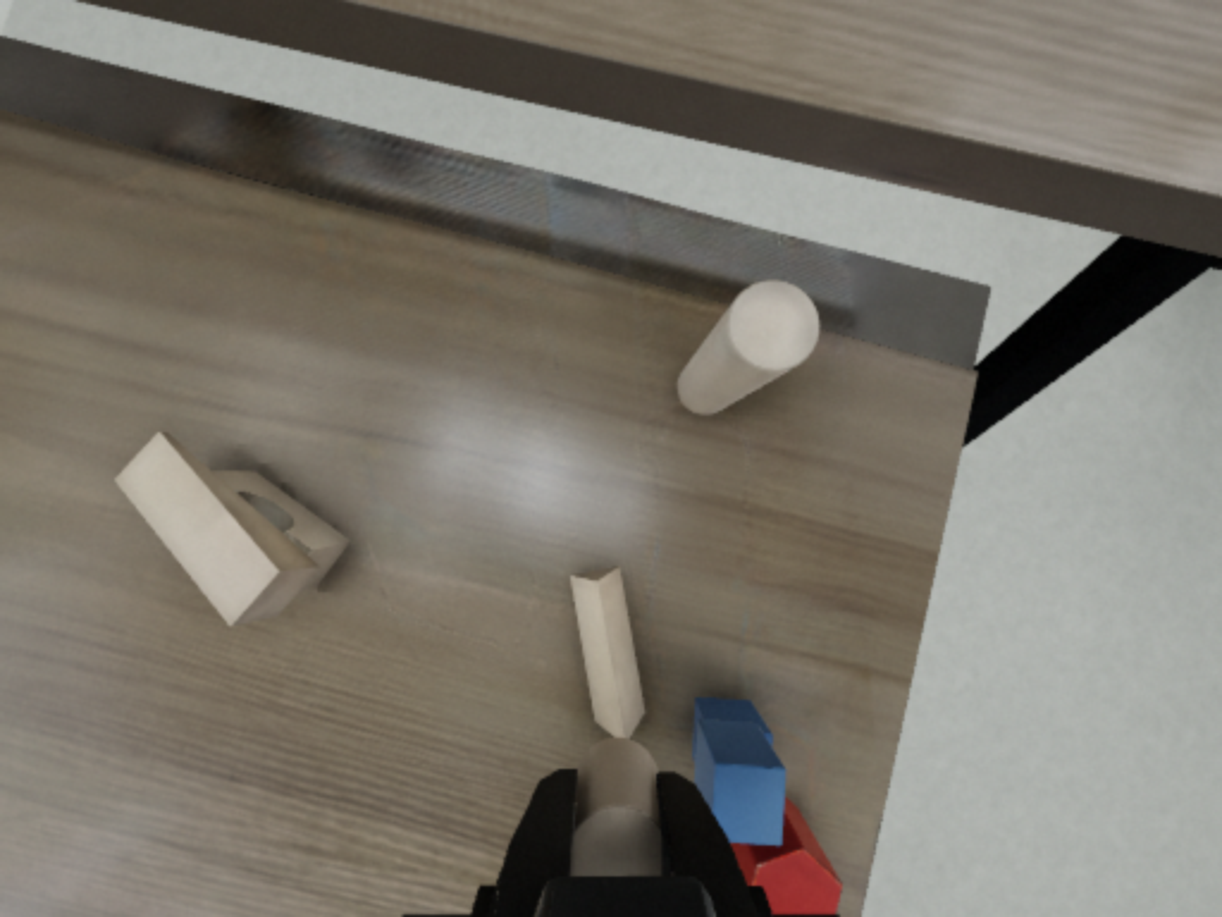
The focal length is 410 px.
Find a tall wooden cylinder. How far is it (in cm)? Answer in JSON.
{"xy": [738, 357], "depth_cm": 13.1}
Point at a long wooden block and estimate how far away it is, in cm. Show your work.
Position in the image: (232, 557)
Opposite edges: (129, 464), (286, 605)
Apparent span = √((286 − 129)² + (605 − 464)²) = 211 px
Physical span ≈ 9.5 cm
Distance from the camera = focal length × physical span / apparent span = 410 × 9.5 / 211 = 18.5 cm
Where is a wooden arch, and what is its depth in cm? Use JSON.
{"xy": [323, 536], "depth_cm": 20.1}
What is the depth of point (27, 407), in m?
0.215
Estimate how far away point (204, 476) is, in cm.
18.0
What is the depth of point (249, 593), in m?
0.165
